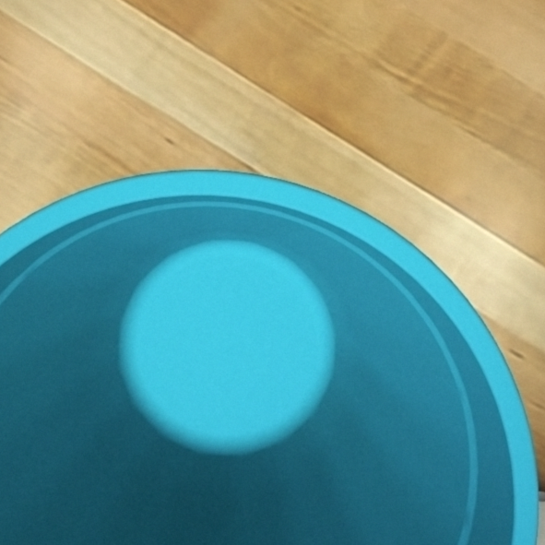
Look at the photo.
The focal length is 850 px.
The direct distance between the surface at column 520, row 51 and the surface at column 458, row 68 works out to 1 inch.
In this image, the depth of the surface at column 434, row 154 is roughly 12 inches.
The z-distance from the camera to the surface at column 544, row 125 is 12 inches.
